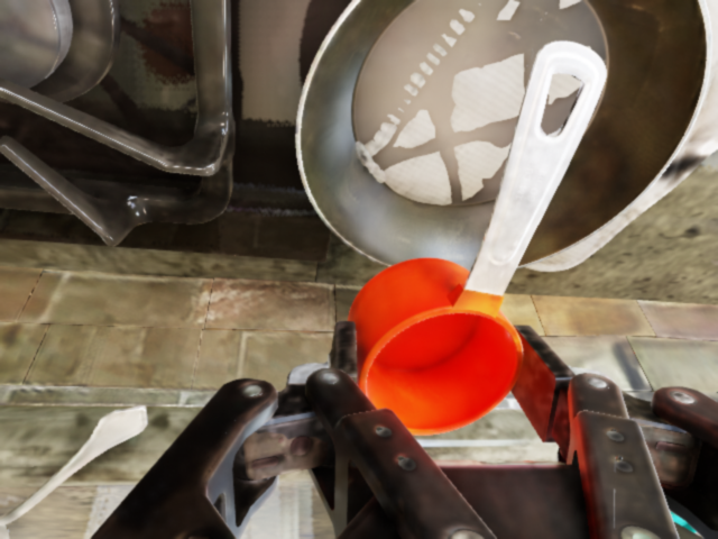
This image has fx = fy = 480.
Straight-line distance, the surface at <131, 398> to the stovetop grate seen at <211, 195>: five inches.
The real-world distance between the metal spoon seen at <113, 425> and the surface at <485, 100> is approximately ten inches.
The straight-line distance between the surface at <673, 112> and the surface at <236, 281> is twelve inches.
The measuring cup seen at <436, 311> lies at a distance from the surface at <152, 210> of about eight inches.
The actual distance between the surface at <573, 143> and the surface at <312, 145> is close to six inches.
Looking through the camera, the stovetop grate seen at <211, 195> is about eleven inches away.
